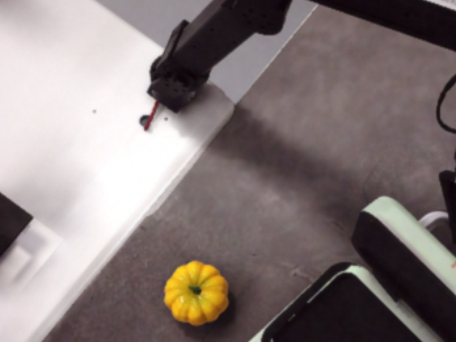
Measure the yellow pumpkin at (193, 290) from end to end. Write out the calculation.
Physical size ≈ 8.0 cm
Edge pixels: (174, 271), (218, 316)
Size in pixels = √((218 - 174)² + (316 - 271)²) = 63 px
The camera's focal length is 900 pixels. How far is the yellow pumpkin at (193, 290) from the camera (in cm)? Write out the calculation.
Depth = focal length · physical size / size in pixels = 900 · 8.0 / 63 = 114.3 cm
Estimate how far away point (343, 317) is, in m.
1.136
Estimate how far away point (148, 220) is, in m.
1.225
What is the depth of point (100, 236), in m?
1.213
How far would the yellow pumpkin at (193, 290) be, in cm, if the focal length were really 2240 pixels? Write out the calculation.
Depth = focal length · physical size / size in pixels = 2240 · 8.0 / 63 = 284.4 cm
